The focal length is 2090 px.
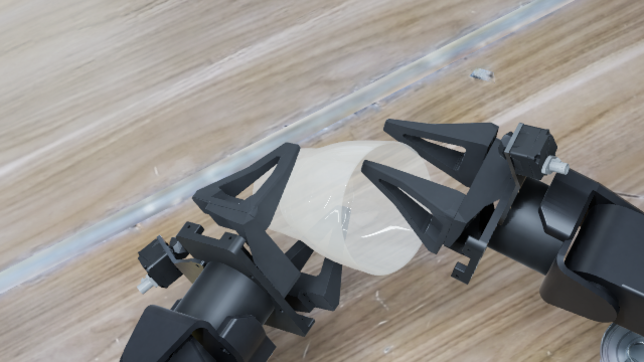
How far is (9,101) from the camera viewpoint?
179.3 cm

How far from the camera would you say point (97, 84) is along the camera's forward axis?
1795 mm

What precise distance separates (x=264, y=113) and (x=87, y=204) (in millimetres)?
168

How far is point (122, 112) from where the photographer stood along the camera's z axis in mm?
1778

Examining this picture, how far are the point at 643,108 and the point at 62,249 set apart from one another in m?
0.493

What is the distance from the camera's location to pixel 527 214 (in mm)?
1414

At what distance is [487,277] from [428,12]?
0.264 m

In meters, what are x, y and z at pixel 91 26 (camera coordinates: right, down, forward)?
(-0.202, -0.135, 1.827)

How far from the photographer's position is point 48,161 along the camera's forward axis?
1.758m

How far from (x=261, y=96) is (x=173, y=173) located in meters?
0.103

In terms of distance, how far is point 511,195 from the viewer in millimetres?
1389

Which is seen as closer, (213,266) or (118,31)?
(213,266)

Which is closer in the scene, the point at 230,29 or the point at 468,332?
the point at 468,332

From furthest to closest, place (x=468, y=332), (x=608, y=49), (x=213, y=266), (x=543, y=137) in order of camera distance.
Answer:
1. (x=608, y=49)
2. (x=468, y=332)
3. (x=213, y=266)
4. (x=543, y=137)

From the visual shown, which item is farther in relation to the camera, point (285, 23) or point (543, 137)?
point (285, 23)

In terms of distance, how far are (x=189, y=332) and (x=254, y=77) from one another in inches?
16.47

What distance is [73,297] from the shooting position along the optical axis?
5.541 ft

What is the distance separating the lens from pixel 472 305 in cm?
165.5

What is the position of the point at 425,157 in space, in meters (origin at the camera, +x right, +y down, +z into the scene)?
(0.073, -0.017, 1.473)

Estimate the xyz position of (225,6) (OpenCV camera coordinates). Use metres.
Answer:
(-0.084, -0.152, 1.826)

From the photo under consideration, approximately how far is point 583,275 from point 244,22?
20.34 inches

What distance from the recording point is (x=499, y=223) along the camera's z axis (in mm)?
1412

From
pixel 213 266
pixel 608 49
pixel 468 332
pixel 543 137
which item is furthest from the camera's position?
pixel 608 49
